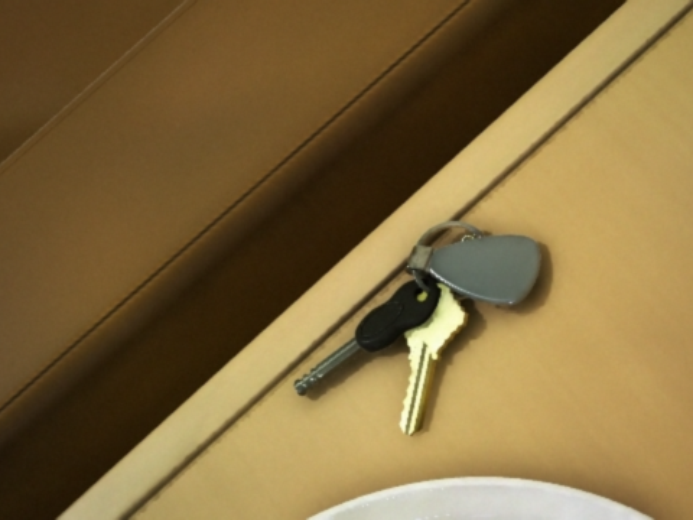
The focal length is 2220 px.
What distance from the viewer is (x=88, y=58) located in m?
1.225

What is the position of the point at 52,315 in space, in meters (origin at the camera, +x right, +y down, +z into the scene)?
(-0.114, 0.022, 0.866)

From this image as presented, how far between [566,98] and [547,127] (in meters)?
0.012

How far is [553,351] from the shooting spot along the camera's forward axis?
718 mm

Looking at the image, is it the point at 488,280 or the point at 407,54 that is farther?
the point at 407,54

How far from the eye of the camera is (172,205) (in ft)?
2.831

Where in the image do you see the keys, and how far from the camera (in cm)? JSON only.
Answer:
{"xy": [475, 272], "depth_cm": 73.4}

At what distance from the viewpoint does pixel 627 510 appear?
661 mm

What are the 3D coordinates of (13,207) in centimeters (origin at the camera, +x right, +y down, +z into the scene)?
(-13.4, -2.1, 89.7)

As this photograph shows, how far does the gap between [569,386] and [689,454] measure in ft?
0.158

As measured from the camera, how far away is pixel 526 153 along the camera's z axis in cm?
75.0

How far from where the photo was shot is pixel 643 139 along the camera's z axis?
73.4 cm

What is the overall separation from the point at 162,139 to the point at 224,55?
0.042 metres

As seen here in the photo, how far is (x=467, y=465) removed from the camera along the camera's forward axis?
2.346 ft

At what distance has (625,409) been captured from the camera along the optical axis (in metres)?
0.698

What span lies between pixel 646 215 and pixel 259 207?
0.605ft

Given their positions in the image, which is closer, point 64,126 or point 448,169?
point 448,169
